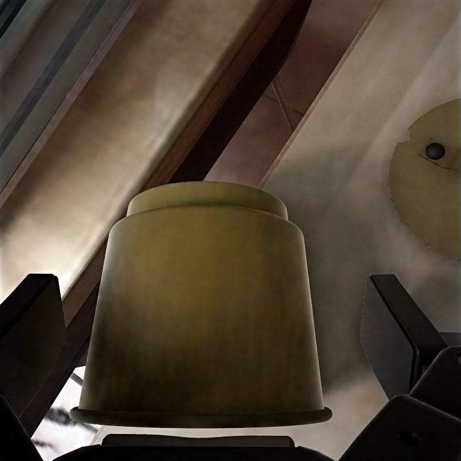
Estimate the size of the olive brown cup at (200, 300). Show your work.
True size ≈ 6.0 cm
Edge pixels: (200, 181), (200, 428)
Size in the image = 428 − 181 = 247 px
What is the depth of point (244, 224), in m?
0.117
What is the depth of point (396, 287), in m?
0.120
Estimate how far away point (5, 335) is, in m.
0.100
